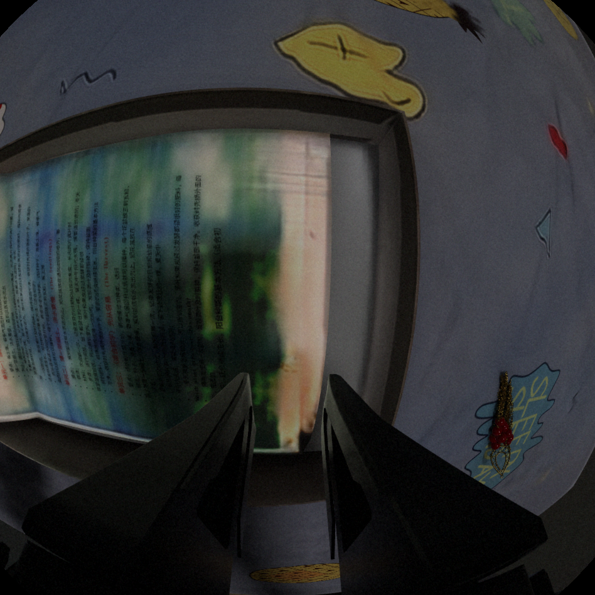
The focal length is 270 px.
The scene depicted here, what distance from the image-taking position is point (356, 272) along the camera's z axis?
0.137 m

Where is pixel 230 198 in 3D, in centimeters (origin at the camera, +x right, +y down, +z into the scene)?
(-3.1, -4.7, 12.0)

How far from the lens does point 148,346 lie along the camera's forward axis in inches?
5.04

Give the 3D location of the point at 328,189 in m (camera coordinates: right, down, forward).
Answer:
(0.015, -0.053, 0.125)

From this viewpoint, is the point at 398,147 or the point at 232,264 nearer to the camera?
the point at 398,147

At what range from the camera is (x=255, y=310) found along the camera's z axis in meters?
0.132

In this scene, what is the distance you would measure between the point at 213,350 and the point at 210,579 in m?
0.107

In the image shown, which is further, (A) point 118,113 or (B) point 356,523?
(A) point 118,113

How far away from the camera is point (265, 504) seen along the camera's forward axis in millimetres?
110

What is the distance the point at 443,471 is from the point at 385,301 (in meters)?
0.097

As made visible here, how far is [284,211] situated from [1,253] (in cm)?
19.3

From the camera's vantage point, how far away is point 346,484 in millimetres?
69

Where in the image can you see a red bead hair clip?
(506, 434)

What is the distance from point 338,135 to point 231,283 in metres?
0.092

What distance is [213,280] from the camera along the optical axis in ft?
0.417

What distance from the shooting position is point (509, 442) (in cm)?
17.1

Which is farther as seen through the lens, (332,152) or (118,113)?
(332,152)

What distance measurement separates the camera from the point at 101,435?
0.134 metres
